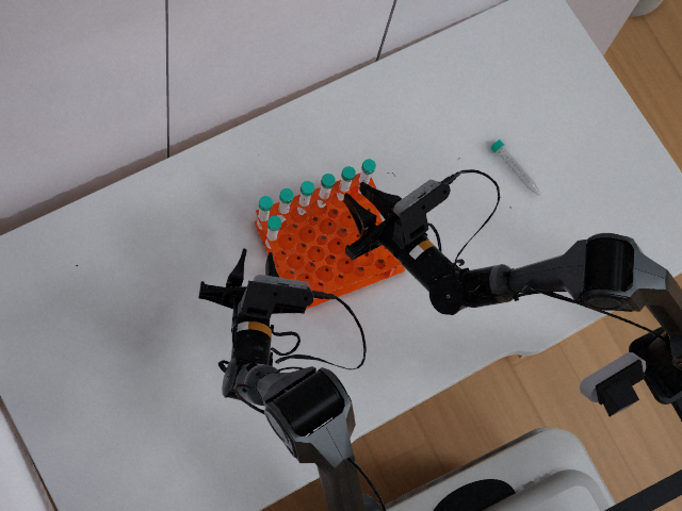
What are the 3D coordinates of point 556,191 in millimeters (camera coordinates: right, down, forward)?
(376, -112, 2272)

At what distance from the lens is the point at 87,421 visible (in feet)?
6.695

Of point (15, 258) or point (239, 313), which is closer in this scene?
point (239, 313)

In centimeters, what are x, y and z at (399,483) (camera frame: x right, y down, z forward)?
(12.5, 49.4, 281.7)

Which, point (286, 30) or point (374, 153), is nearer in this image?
point (286, 30)

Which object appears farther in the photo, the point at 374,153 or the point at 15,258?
the point at 374,153

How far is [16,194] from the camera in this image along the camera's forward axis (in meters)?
2.119

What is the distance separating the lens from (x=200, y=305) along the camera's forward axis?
6.974ft

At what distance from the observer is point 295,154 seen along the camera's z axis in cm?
223.5

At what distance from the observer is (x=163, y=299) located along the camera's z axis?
2.121 metres

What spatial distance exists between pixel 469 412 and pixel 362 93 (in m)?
0.906

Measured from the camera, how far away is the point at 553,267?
6.043ft

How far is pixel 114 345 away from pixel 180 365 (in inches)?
4.35

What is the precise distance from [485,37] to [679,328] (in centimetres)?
69.8

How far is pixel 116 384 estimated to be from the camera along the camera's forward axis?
2.065 m

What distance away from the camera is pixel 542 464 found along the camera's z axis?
2.461 m

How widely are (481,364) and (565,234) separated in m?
0.283

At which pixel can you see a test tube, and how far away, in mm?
(515, 165), 2259 mm
